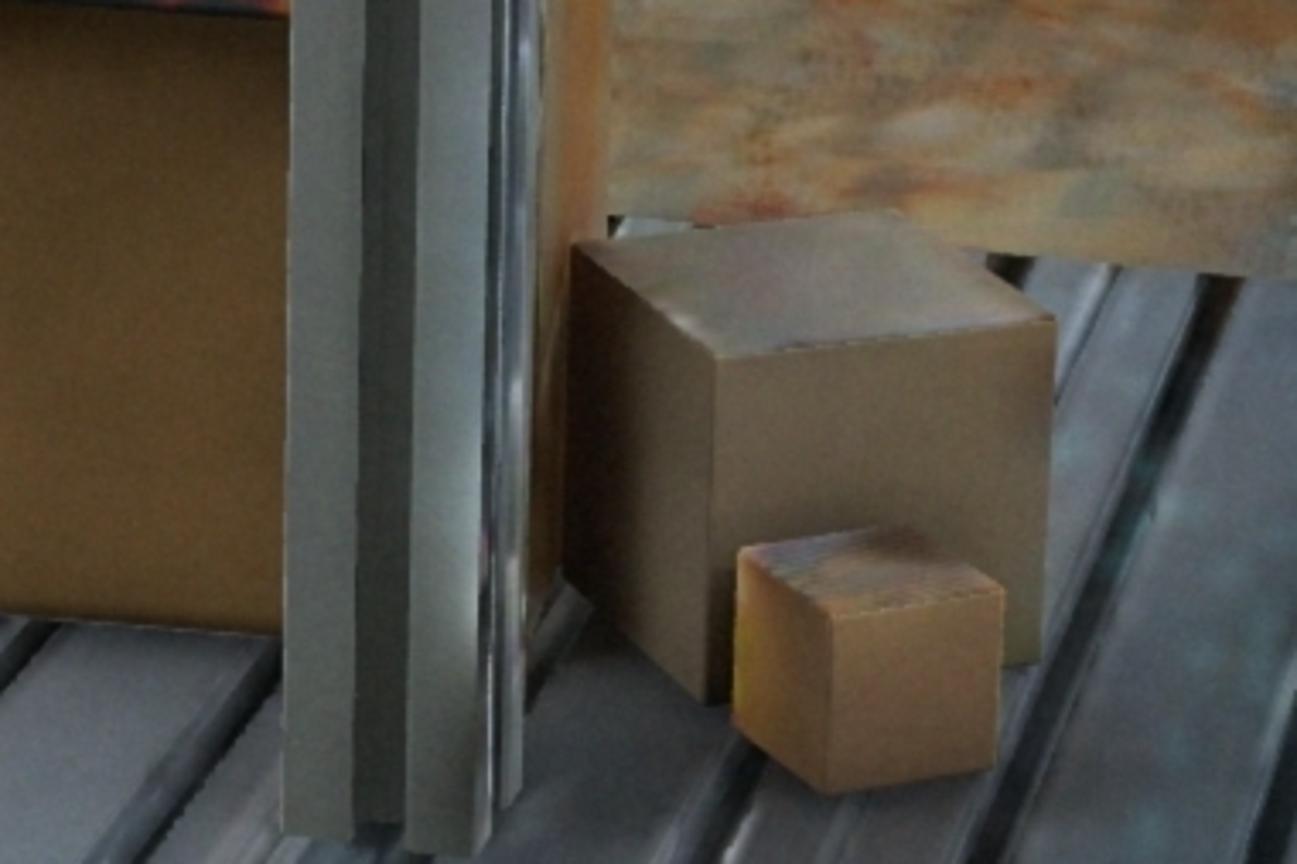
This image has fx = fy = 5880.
The small brown block at (x=834, y=701) is approximately 1.6 inches in width.
